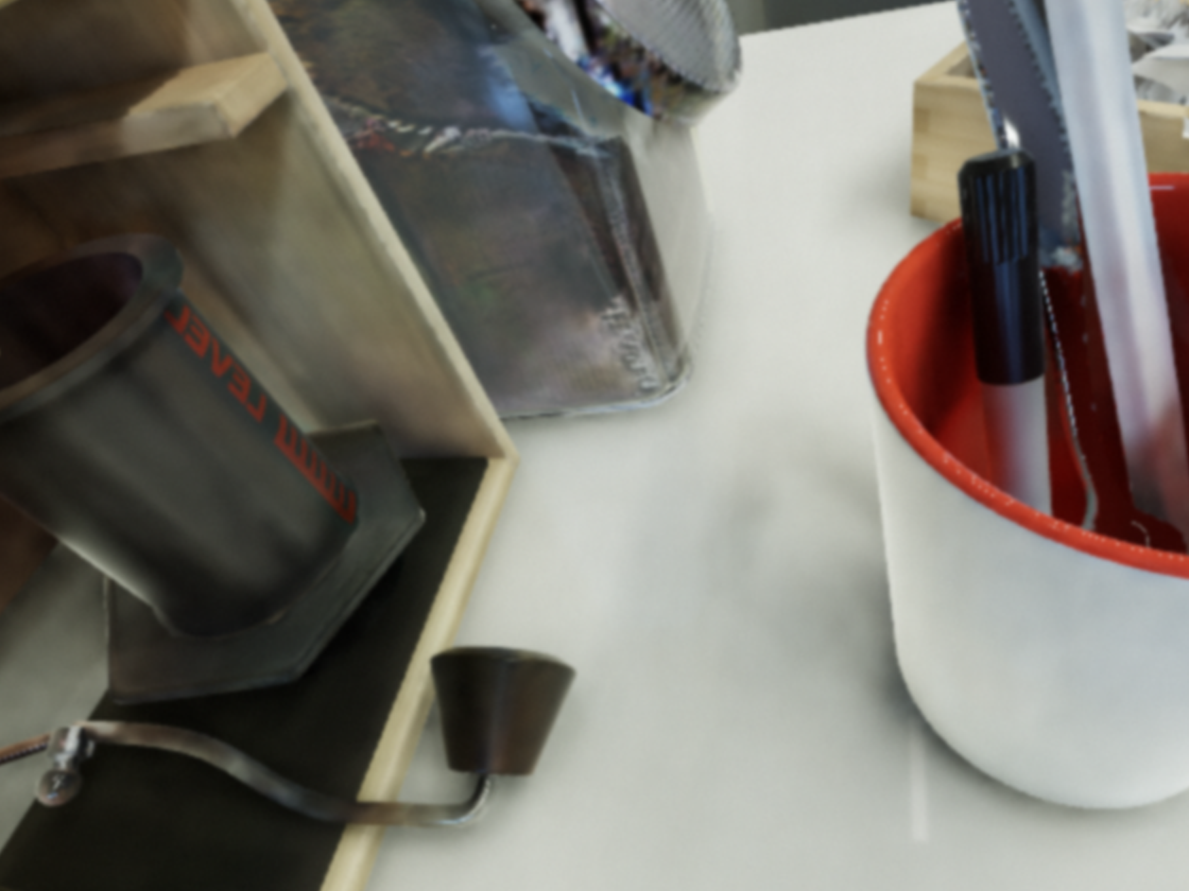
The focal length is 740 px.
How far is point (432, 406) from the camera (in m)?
0.259
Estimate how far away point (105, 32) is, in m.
0.173
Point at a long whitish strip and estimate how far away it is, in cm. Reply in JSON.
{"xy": [1128, 336], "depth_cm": 14.8}
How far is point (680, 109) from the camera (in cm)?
22.8
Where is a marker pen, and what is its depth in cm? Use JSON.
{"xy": [1015, 300], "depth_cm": 13.5}
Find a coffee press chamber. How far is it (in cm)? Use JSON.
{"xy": [92, 355], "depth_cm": 15.3}
